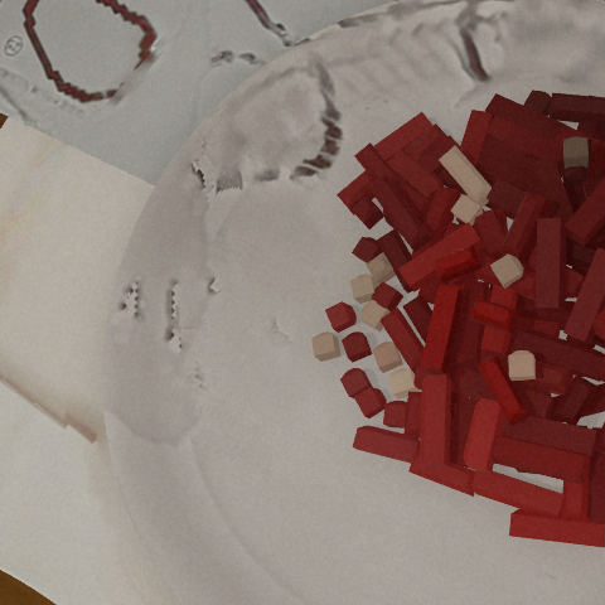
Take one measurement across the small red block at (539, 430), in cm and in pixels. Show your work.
Actual size ≈ 2.1 cm
Opposite edges: (503, 423), (594, 443)
Size in pixels = √((594 - 503)² + (443 - 423)²) = 93 px
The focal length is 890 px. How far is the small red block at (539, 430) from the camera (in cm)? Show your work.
Distance = focal length · actual size / size in pixels = 890 · 2.1 / 93 = 20.1 cm
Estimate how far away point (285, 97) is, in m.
0.25
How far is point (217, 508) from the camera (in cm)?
22.6
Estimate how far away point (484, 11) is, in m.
0.23
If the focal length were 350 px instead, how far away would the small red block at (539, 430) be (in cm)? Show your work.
Distance = focal length · actual size / size in pixels = 350 · 2.1 / 93 = 7.9 cm
